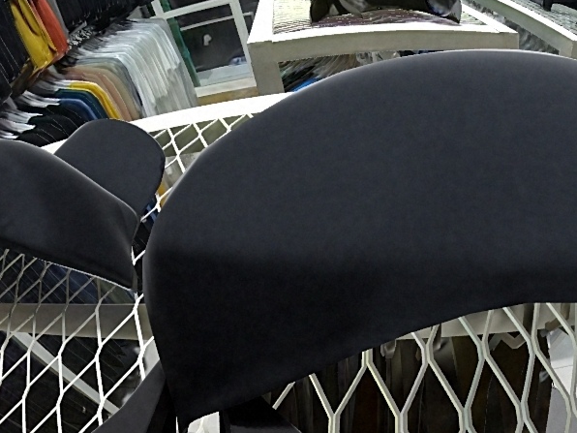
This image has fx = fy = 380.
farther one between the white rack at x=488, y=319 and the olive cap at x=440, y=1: the olive cap
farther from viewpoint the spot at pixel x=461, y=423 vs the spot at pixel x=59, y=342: the spot at pixel x=59, y=342
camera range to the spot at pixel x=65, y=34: 1.133 m
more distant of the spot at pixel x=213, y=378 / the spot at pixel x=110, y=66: the spot at pixel x=110, y=66
